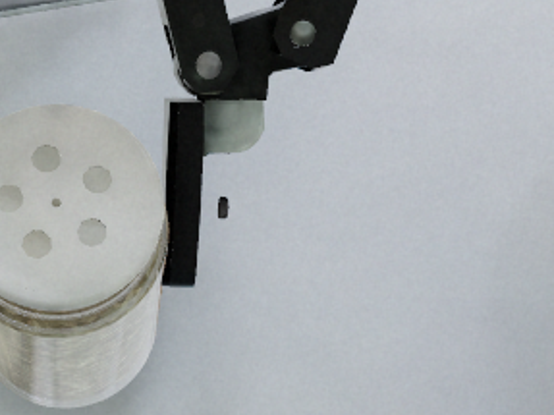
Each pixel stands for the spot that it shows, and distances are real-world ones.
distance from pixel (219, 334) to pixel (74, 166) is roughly 0.110 meters
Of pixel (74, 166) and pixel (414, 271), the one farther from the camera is pixel (414, 271).
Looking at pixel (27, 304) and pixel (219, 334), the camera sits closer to pixel (27, 304).
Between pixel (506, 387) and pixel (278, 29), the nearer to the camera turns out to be pixel (278, 29).
